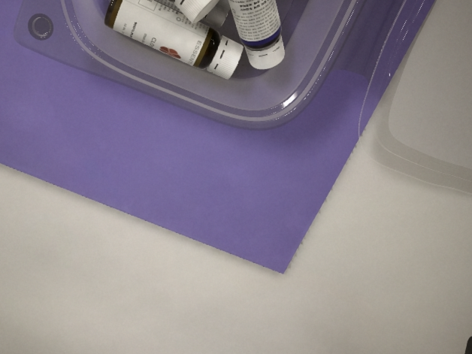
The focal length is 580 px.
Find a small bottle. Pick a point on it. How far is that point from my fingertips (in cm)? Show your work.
Where the fingertips would meet: pixel (178, 334), depth ≈ 10.1 cm
Small bottle: pixel (187, 43), depth ≈ 32.4 cm
Ahead = object depth - fingertip depth = 32.4 - 10.1 = 22.3 cm
Right of the fingertips ≈ 0.1 cm
Down from the fingertips ≈ -11.7 cm
Distance = √(ahead² + right² + down²) = √(22.3² + 0.1² + (-11.7)²) = 25.2 cm
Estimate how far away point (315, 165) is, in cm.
37.8
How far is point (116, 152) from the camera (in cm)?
37.5
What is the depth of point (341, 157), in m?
0.38
